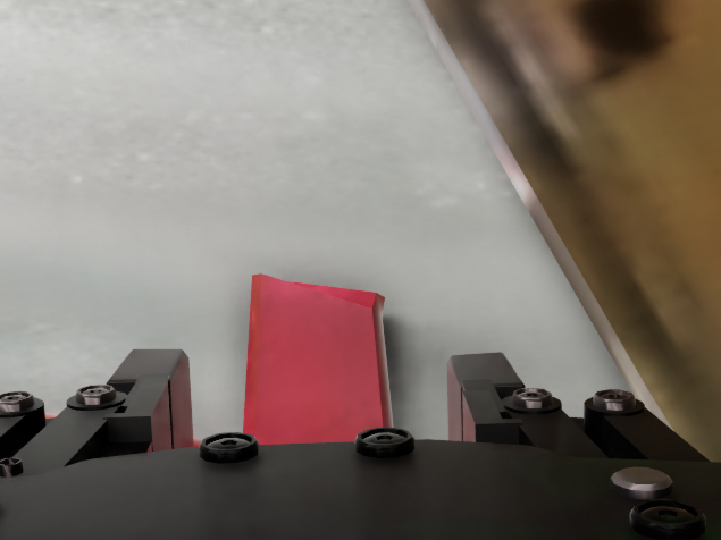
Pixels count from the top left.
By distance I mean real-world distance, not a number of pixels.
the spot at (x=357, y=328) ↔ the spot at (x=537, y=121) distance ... 51mm
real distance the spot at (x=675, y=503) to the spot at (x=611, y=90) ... 124mm
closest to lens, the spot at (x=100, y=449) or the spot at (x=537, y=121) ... the spot at (x=100, y=449)
